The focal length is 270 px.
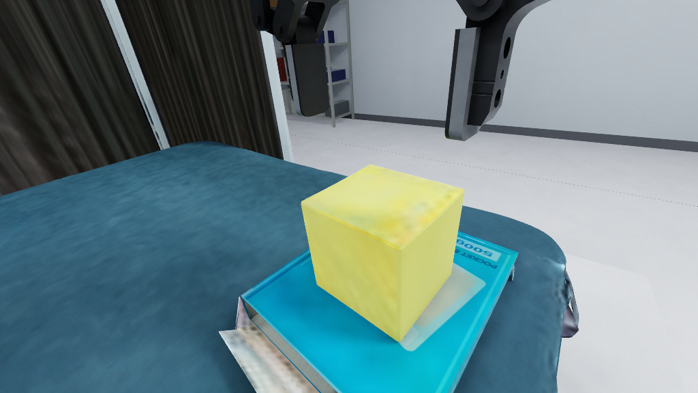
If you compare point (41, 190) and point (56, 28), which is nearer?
point (41, 190)

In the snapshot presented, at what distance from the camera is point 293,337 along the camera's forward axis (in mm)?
162

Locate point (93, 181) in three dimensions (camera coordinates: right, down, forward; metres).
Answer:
(-0.438, -0.025, 0.466)

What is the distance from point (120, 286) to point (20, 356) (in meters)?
0.067

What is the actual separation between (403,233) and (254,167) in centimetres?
40.5

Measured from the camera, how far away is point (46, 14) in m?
0.698

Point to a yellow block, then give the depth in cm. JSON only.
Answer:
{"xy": [375, 244], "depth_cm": 13.1}

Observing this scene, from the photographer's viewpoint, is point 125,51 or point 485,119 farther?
point 125,51

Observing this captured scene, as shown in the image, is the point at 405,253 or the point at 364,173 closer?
the point at 405,253

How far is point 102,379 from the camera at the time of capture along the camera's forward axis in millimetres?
174

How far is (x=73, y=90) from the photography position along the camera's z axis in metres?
0.759

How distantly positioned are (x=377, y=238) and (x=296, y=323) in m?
0.086

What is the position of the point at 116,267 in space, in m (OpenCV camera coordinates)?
(-0.229, 0.069, 0.268)

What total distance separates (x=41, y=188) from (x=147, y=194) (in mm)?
213

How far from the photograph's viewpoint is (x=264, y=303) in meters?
0.186

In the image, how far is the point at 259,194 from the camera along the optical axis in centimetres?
38.6

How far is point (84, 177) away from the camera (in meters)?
0.485

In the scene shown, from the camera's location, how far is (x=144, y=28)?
2.828ft
